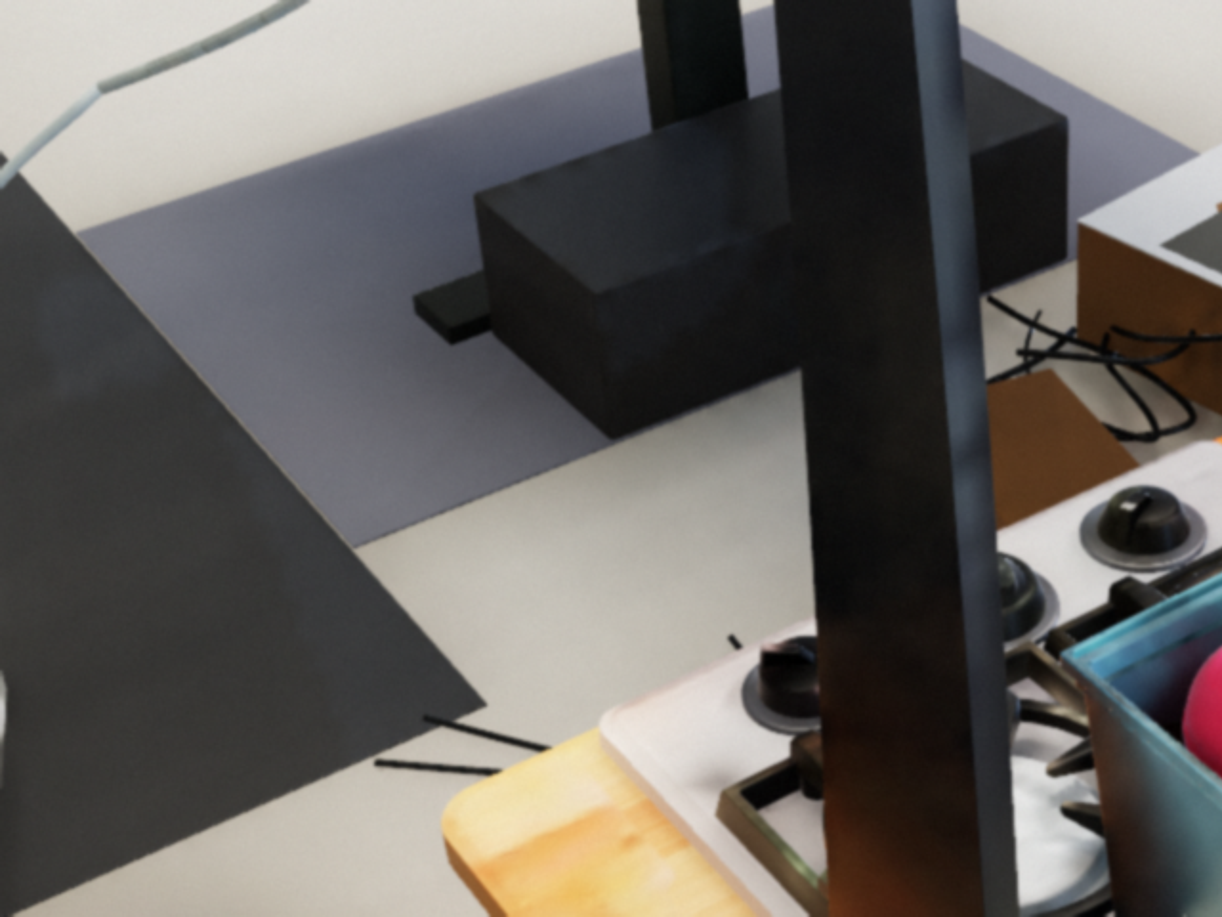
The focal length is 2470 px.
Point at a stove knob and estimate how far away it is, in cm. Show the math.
Location: (1144, 530)
Edge pixels: (1098, 520), (1189, 520)
Size in pixels = 1189 - 1098 = 91 px
Physical size ≈ 3.5 cm
Distance from the camera = focal length × physical size / size in pixels = 2470 × 3.5 / 91 = 95.0 cm
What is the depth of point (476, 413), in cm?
213.5
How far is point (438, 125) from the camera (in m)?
2.601
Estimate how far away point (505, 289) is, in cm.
216.9
